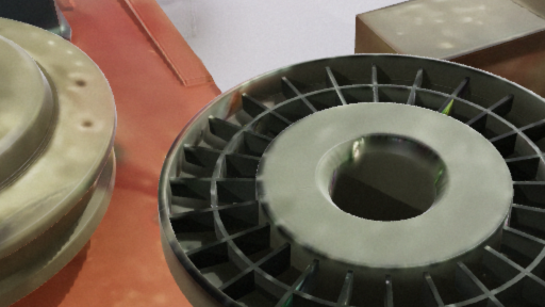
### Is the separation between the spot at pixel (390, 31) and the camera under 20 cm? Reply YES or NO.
NO.

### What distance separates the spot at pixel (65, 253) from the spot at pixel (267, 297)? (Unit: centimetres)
Around 15.5 cm.

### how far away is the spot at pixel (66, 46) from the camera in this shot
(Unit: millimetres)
Around 442 mm.

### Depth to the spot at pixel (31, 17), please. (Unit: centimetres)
Around 55.1 cm.

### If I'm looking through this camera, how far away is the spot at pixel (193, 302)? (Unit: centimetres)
Around 23.7 cm.

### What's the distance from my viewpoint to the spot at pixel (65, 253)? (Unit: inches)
Around 14.4 in.

